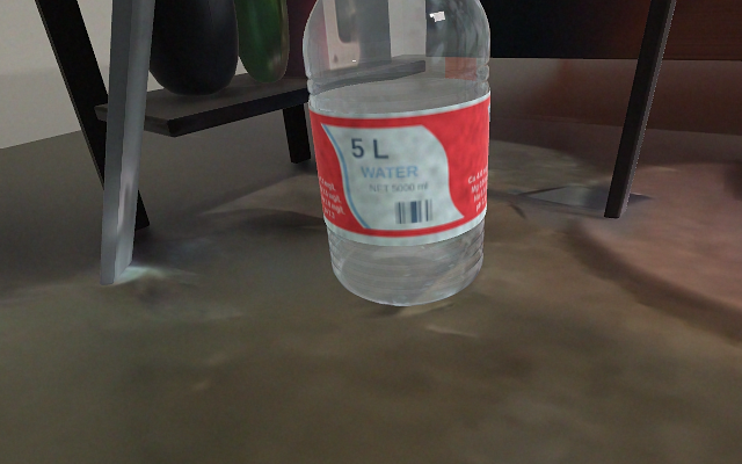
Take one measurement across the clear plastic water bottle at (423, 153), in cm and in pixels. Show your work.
True size ≈ 15.3 cm
Endpoints: (315, 153), (488, 153)
Size in the image = 488 − 315 = 173 px
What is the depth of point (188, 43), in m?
0.513
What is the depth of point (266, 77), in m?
0.623
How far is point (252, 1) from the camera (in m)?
0.567
